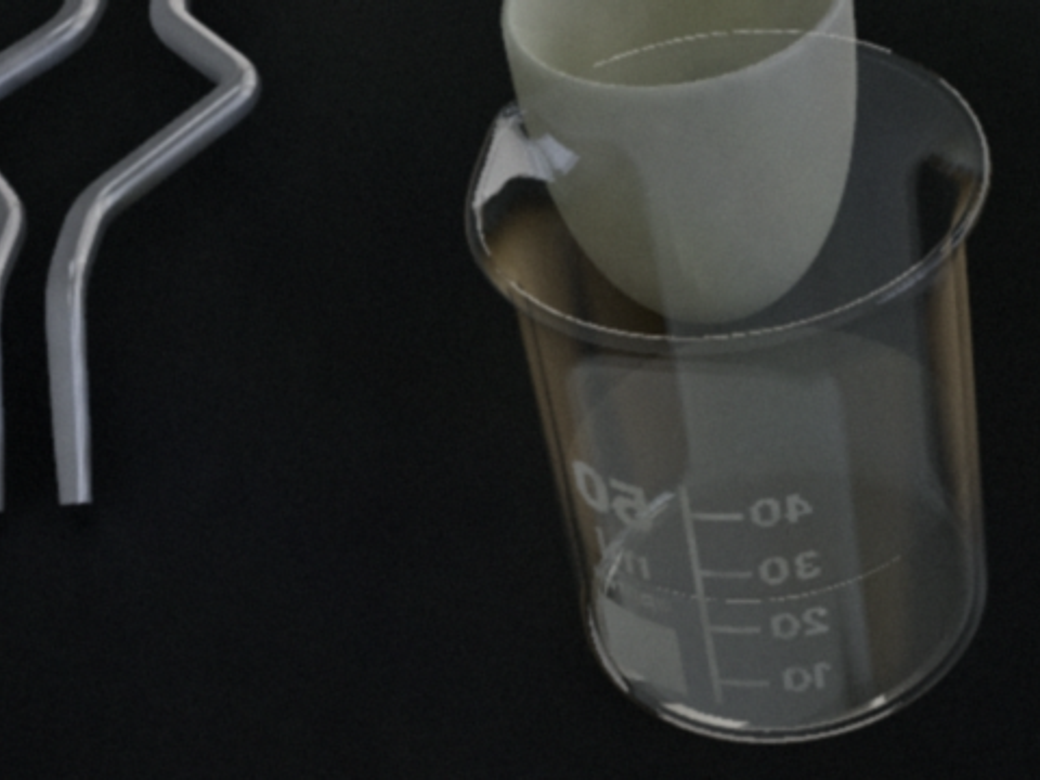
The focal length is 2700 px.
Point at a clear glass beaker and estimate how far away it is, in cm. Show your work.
Pixel: (731, 252)
Opposite edges: (728, 33), (728, 740)
Apparent size = 740 - 33 = 707 px
Real size ≈ 7.5 cm
Distance = focal length * real size / apparent size = 2700 * 7.5 / 707 = 28.6 cm
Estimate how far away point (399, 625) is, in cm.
31.2
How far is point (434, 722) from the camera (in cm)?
30.0
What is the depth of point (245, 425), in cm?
34.3
